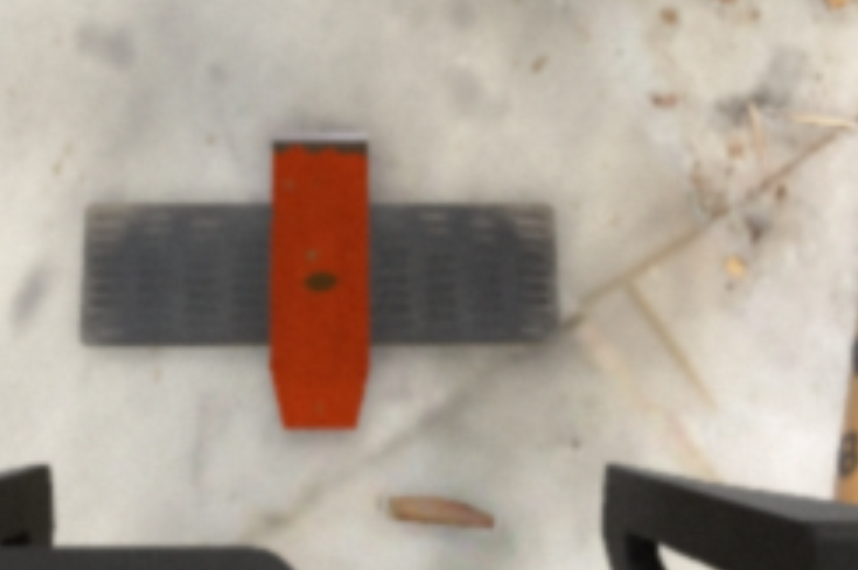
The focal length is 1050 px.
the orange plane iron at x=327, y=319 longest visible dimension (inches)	4.1
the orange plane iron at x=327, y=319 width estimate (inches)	1.3
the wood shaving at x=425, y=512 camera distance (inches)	13.9
